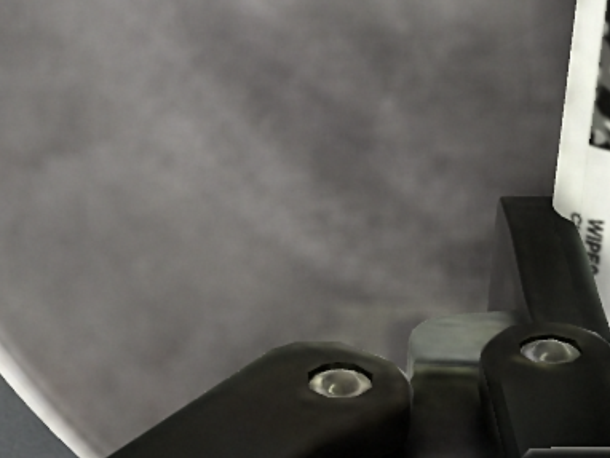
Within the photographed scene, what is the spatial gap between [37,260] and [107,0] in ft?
0.125

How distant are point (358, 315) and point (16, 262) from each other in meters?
0.054

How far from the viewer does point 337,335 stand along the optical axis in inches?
7.46

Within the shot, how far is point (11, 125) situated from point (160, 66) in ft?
0.097

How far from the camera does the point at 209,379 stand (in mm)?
172

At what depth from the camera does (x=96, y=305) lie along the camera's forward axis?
164mm

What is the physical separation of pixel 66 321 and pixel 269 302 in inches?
1.38

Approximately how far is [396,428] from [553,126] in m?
0.089

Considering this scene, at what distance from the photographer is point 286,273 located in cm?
19.0

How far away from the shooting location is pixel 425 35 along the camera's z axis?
0.633ft

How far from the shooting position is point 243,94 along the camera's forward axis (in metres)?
0.191

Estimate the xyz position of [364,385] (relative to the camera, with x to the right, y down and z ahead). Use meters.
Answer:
(0.005, 0.013, 0.121)

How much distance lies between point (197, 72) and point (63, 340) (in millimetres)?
47

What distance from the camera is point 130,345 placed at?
0.165 metres

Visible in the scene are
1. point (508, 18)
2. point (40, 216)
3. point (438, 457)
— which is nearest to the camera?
point (438, 457)

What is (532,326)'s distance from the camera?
12.9 cm

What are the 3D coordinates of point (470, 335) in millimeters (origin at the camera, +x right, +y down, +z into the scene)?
(16, 10, 140)

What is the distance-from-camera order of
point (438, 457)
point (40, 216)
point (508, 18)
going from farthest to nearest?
1. point (508, 18)
2. point (40, 216)
3. point (438, 457)

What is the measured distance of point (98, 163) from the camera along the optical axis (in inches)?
6.84

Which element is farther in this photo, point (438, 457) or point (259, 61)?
point (259, 61)

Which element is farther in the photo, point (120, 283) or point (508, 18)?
point (508, 18)

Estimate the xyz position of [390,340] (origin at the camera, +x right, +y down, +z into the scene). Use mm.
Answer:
(11, 15, 193)

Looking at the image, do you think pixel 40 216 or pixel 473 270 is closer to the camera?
pixel 40 216
